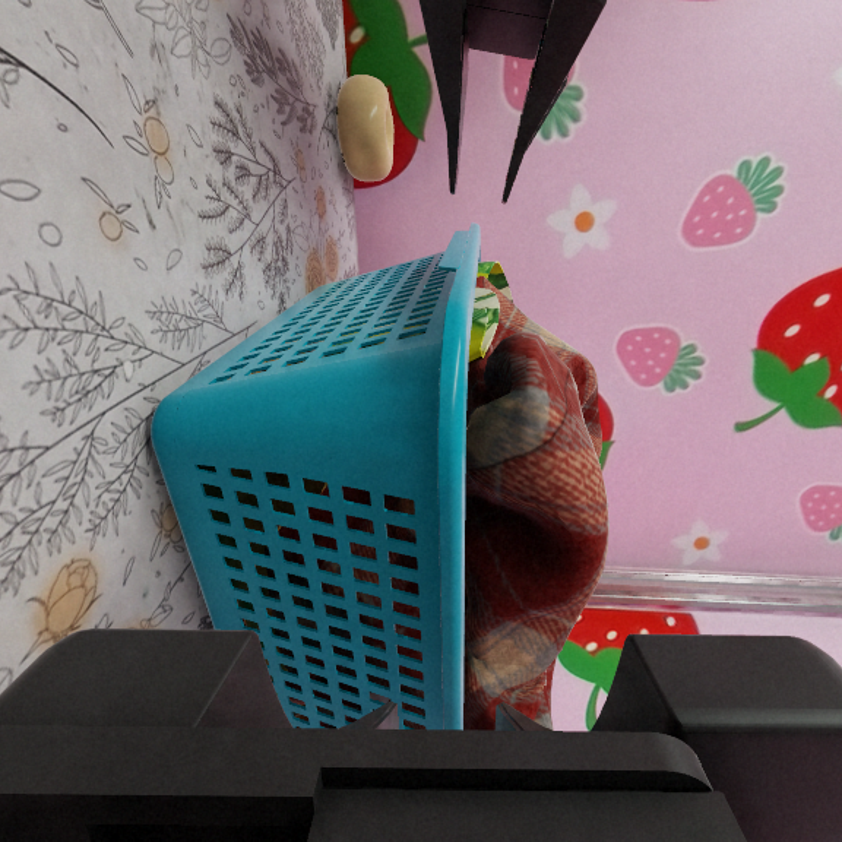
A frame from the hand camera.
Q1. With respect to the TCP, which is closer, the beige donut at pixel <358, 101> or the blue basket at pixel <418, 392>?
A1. blue basket

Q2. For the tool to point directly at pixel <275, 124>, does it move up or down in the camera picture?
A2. up

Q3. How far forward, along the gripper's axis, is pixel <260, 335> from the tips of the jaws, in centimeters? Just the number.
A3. 11.1

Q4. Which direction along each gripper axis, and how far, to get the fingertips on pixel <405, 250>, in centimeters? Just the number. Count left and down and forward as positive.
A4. (+4.8, -12.8, +40.6)

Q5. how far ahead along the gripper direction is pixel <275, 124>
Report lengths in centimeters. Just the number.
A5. 18.5

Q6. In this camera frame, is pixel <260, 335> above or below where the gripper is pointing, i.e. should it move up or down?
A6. up

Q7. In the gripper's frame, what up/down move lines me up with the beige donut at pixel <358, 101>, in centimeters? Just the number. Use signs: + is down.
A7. -22.7

